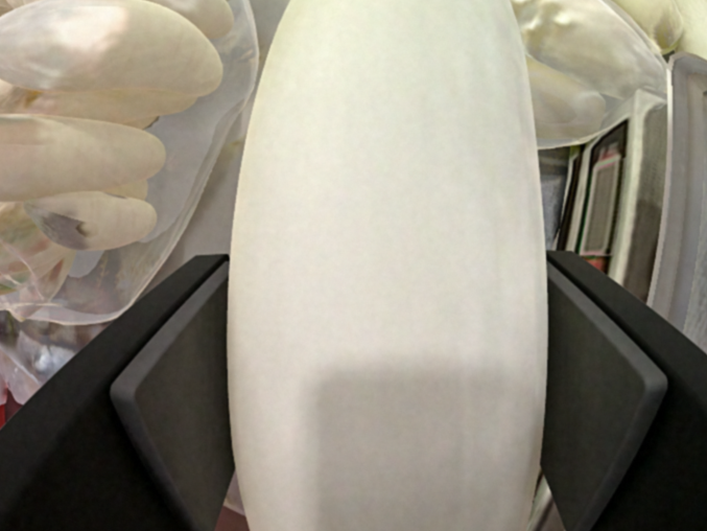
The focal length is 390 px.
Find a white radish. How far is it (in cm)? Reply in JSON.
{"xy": [425, 415], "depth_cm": 3.2}
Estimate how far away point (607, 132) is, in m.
0.19
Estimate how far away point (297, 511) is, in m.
0.04
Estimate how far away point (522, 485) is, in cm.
3.8
